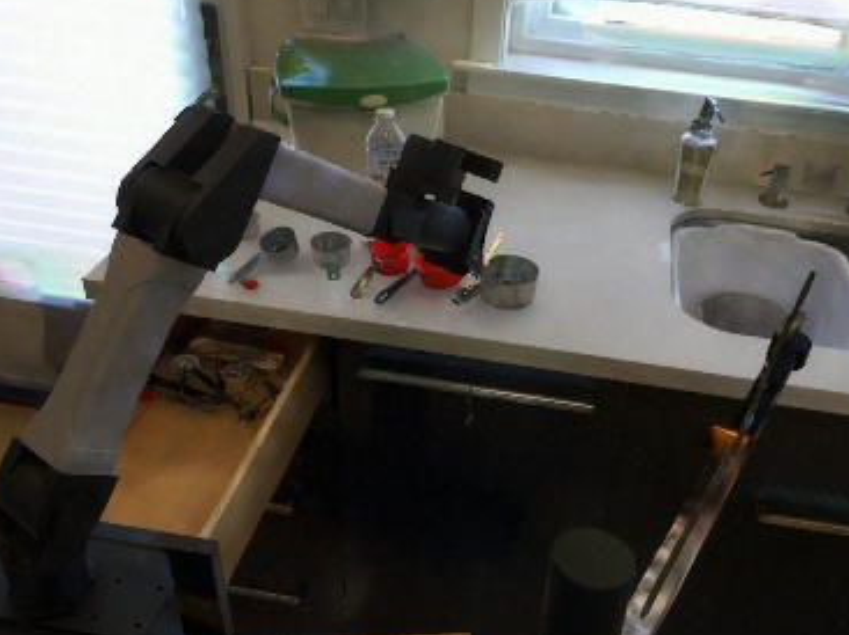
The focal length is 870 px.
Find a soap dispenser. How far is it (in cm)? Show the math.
Location: (694, 158)
Edge pixels: (680, 203), (713, 99)
Size in pixels = √((713 − 680)² + (203 − 99)²) = 109 px
Real size ≈ 18.8 cm
Depth = focal length × real size / size in pixels = 870 × 18.8 / 109 = 150.1 cm
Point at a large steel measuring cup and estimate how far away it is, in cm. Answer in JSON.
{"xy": [506, 288], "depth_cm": 120.5}
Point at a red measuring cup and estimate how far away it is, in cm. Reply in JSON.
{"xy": [393, 256], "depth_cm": 132.1}
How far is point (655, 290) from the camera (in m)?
1.305
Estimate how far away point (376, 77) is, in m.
1.349
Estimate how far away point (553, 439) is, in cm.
127.0
